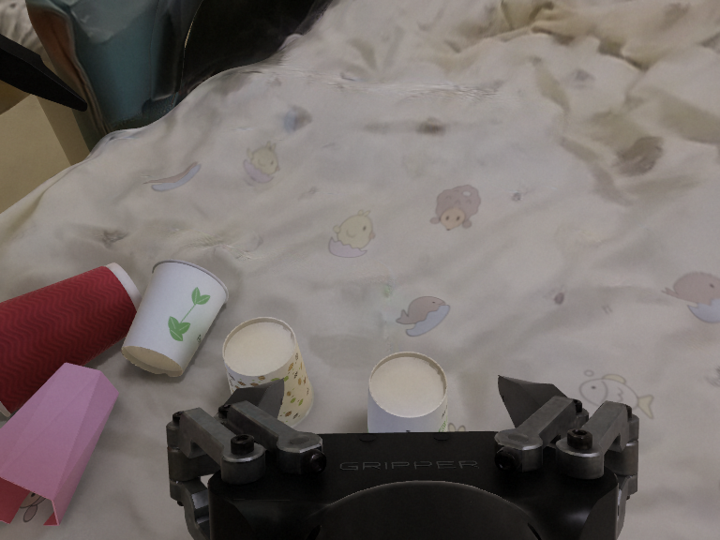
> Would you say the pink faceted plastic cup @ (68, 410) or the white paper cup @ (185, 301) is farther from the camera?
The white paper cup is the more distant one.
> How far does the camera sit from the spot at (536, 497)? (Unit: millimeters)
About 105 mm from the camera.
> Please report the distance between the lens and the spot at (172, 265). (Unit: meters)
Close to 0.433 m.
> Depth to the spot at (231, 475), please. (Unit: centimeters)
11.1 cm from the camera.
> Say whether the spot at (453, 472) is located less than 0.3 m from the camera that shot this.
Yep
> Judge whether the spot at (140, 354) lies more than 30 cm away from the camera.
Yep
